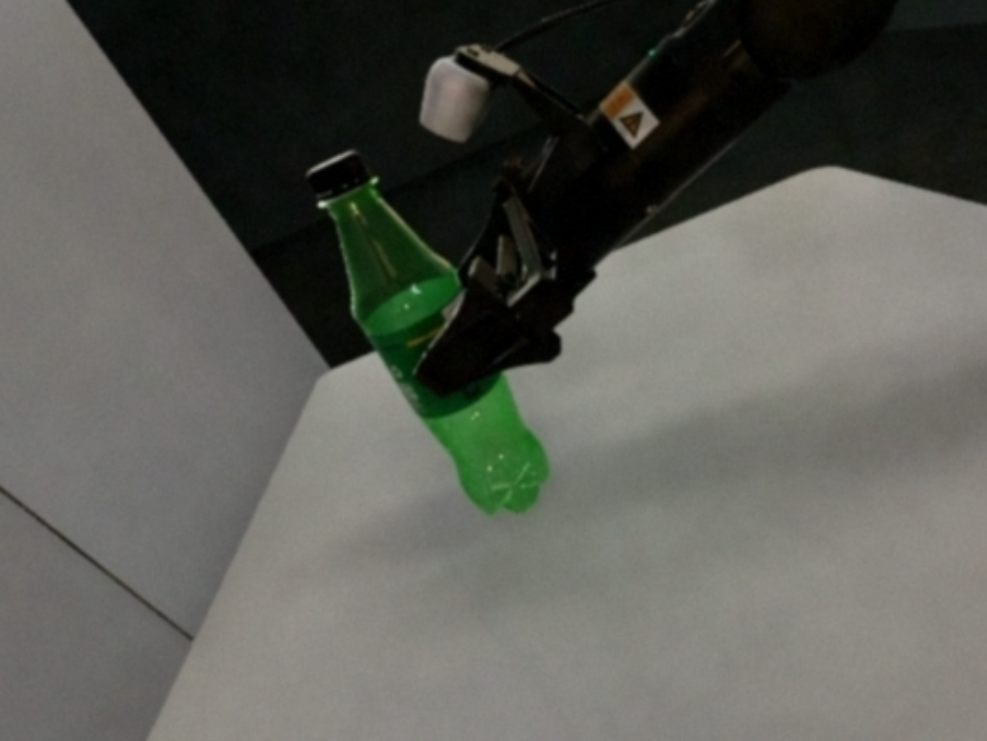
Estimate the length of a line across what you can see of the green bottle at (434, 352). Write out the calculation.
Physical size ≈ 21.5 cm
Opposite edges: (353, 190), (514, 512)
Size in the image = √((514 - 353)² + (512 - 190)²) = 360 px
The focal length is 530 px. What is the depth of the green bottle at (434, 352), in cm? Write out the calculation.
Depth = focal length · physical size / size in the image = 530 · 21.5 / 360 = 31.7 cm
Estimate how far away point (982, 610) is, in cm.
21.8
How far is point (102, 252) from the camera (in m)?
0.440
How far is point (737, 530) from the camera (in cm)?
29.0
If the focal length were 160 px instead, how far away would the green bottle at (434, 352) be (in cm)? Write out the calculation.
Depth = focal length · physical size / size in the image = 160 · 21.5 / 360 = 9.6 cm
